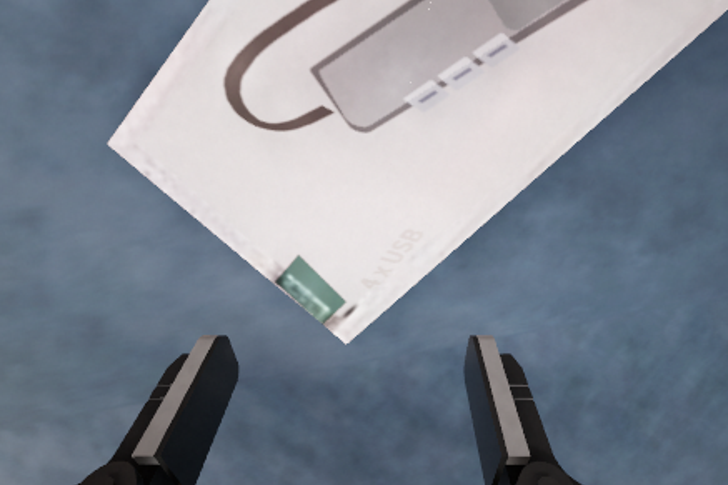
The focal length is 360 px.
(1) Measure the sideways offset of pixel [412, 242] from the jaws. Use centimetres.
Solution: In the left-right direction, pixel [412, 242] is displaced from the claw by 2.1 centimetres right.
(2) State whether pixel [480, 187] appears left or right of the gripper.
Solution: Compared with the jaws, pixel [480, 187] is off to the right.
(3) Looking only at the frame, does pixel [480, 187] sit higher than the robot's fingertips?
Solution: Yes.
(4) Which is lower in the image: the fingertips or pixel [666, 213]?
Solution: The fingertips are lower in the image.
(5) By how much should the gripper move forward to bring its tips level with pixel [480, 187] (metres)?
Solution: In the pointing direction, the distance still to close between the jaws and pixel [480, 187] is 0.029 metres.
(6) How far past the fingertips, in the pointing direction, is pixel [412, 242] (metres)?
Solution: In the pointing direction, the distance still to close between the jaws and pixel [412, 242] is 0.023 metres.
